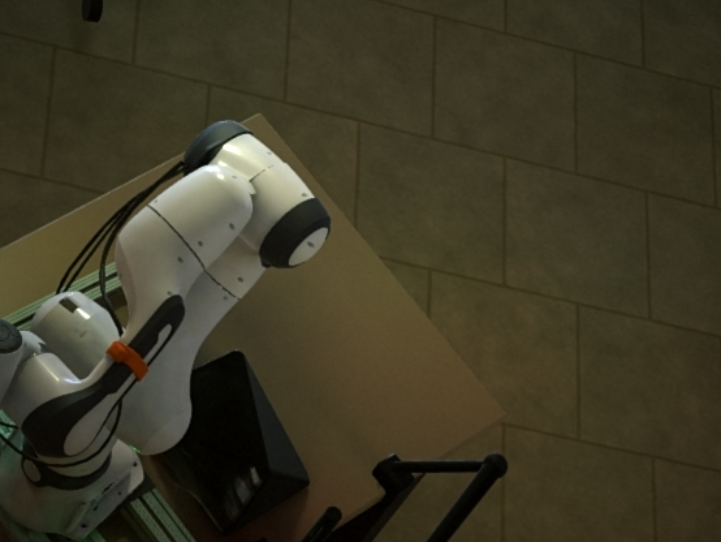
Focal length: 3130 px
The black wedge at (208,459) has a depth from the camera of 4.48m.
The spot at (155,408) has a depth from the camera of 4.11m.
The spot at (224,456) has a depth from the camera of 4.45m.
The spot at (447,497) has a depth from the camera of 5.67m.
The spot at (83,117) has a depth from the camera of 5.82m.
